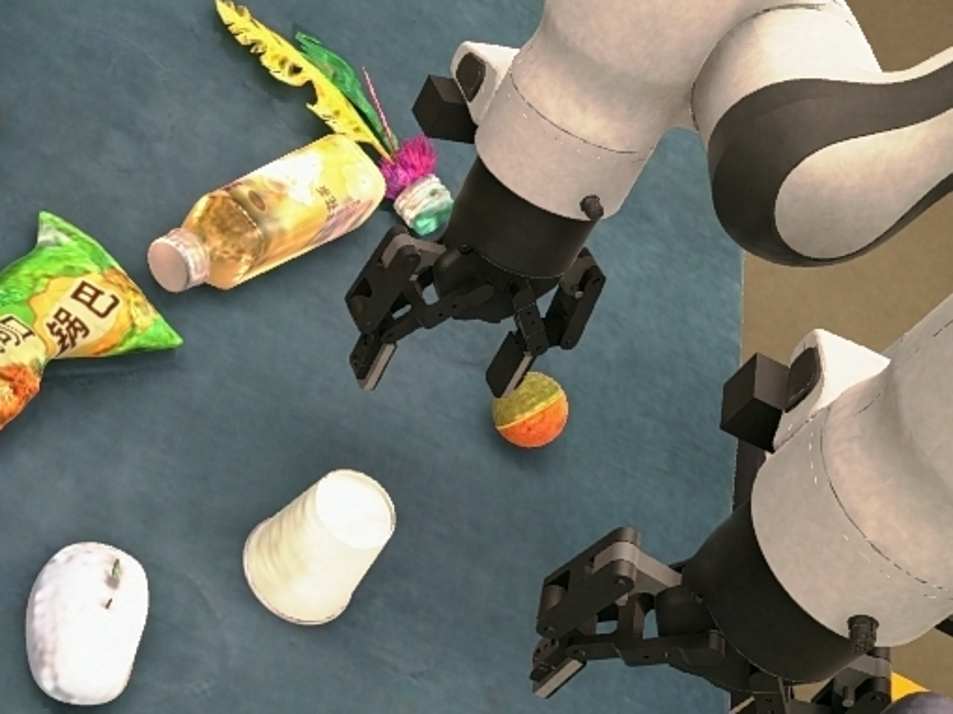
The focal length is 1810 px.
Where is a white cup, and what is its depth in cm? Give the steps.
Pixel: (299, 552)
Endpoints: (272, 610), (359, 473)
Span in the image = √((359 - 272)² + (610 - 473)²) = 162 px
Real span ≈ 10.0 cm
Depth = focal length × real span / span in the image = 1810 × 10.0 / 162 = 111.7 cm
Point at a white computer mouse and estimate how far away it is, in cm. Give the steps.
Pixel: (96, 612)
Endpoints: (28, 606), (139, 639)
Span in the image = √((139 - 28)² + (639 - 606)²) = 116 px
Real span ≈ 6.6 cm
Depth = focal length × real span / span in the image = 1810 × 6.6 / 116 = 103.0 cm
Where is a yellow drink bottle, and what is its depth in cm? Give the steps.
Pixel: (230, 232)
Endpoints: (263, 166), (305, 252)
Span in the image = √((305 - 263)² + (252 - 166)²) = 96 px
Real span ≈ 6.8 cm
Depth = focal length × real span / span in the image = 1810 × 6.8 / 96 = 128.2 cm
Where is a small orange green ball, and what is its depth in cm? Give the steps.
Pixel: (526, 410)
Endpoints: (502, 435), (562, 388)
Span in the image = √((562 - 502)² + (435 - 388)²) = 76 px
Real span ≈ 5.2 cm
Depth = focal length × real span / span in the image = 1810 × 5.2 / 76 = 123.8 cm
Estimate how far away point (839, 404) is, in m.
0.661
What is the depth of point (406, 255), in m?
0.973
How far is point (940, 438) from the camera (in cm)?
60.4
